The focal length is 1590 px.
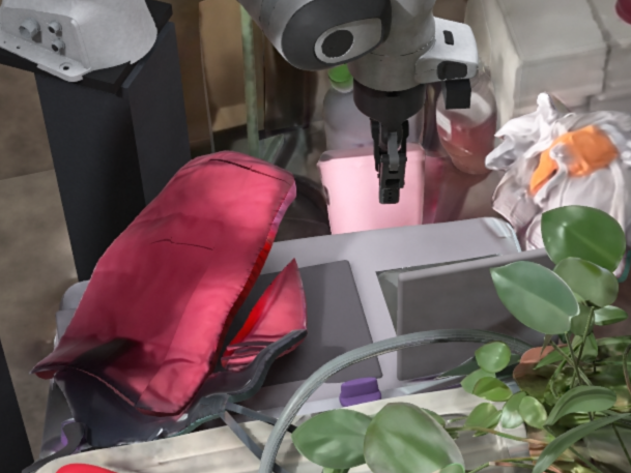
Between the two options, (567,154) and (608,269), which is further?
(567,154)

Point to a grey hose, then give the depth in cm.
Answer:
[303, 392], 169.0 cm

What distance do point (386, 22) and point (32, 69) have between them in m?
0.718

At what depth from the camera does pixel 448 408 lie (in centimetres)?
174.3

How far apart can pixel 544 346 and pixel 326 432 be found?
242mm

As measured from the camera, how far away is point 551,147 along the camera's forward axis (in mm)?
2727

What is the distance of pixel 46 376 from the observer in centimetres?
184.6

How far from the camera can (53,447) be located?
1832mm

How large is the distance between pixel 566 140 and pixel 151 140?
844 mm

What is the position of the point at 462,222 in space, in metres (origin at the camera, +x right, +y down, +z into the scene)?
(0.193, -0.019, 2.093)

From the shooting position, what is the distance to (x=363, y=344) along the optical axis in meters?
1.922

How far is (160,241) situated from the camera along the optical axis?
1913 millimetres

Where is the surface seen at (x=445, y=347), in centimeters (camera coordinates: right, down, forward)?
(15.1, 12.9, 185.8)

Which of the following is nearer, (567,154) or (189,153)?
(189,153)

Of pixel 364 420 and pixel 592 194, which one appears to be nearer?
pixel 364 420

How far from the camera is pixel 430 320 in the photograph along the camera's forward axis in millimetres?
1816

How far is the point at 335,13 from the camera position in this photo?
1468 mm

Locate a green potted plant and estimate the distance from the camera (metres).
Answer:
[560,408], 1.423 metres

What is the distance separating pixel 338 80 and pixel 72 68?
981mm
